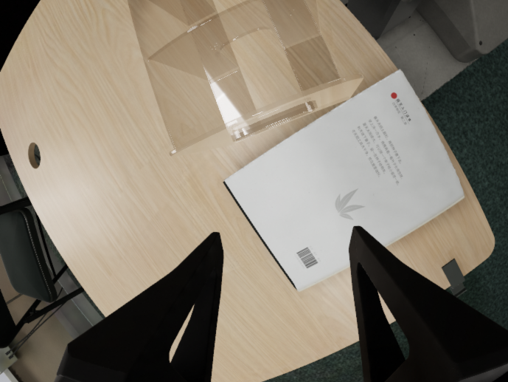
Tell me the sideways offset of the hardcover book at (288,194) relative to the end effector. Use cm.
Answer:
right 0.4 centimetres
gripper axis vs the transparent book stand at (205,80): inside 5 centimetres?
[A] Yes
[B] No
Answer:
[B]
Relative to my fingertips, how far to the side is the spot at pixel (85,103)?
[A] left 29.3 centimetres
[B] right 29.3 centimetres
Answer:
[A]
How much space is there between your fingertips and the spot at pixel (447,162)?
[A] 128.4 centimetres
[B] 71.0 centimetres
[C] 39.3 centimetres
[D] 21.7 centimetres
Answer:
[D]
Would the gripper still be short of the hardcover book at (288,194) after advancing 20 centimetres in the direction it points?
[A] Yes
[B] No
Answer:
[B]
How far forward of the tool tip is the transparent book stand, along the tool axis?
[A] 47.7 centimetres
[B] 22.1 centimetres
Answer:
[B]
